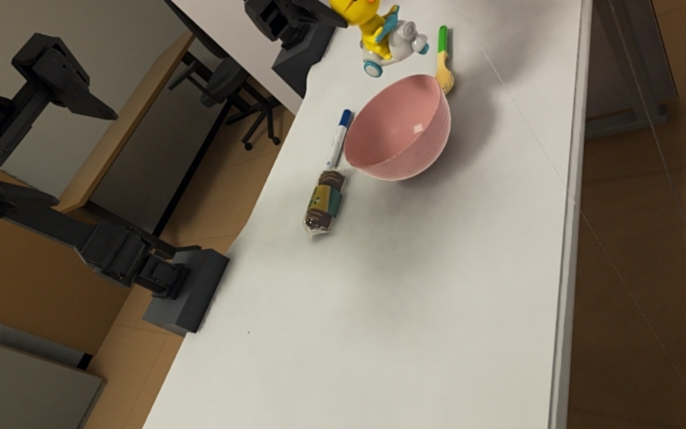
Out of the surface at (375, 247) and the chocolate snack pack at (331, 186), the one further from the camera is the chocolate snack pack at (331, 186).
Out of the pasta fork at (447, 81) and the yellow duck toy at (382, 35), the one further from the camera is the pasta fork.
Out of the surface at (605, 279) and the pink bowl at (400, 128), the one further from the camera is the surface at (605, 279).
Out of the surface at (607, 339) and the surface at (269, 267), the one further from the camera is the surface at (607, 339).
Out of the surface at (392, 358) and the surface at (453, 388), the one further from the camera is the surface at (392, 358).
